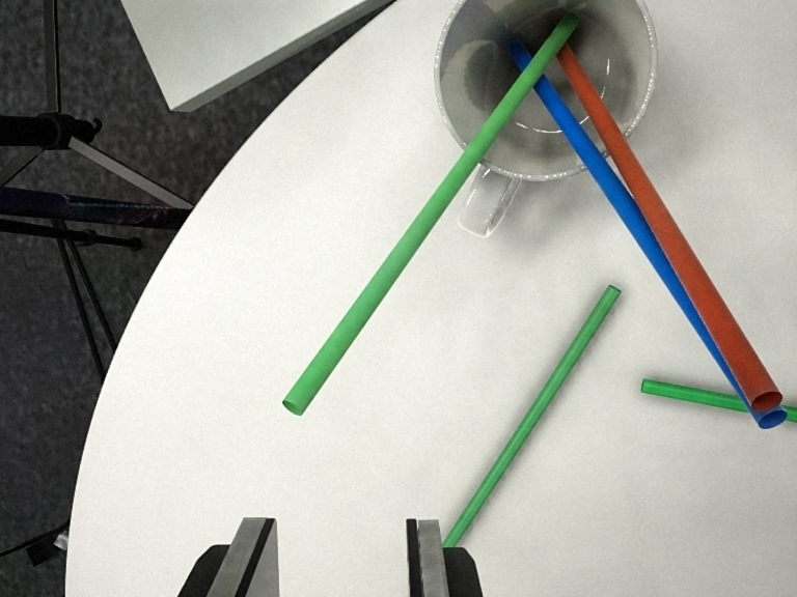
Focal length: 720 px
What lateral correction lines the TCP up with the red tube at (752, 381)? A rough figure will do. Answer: 11 cm to the right
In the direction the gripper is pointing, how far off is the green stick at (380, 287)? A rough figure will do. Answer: 12 cm
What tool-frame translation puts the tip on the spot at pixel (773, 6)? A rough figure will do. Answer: 20 cm to the right, 17 cm up and 23 cm forward
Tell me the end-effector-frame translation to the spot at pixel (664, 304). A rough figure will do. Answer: 16 cm to the right, 1 cm up and 25 cm forward
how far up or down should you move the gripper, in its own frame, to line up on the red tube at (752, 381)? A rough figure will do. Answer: 3 cm up
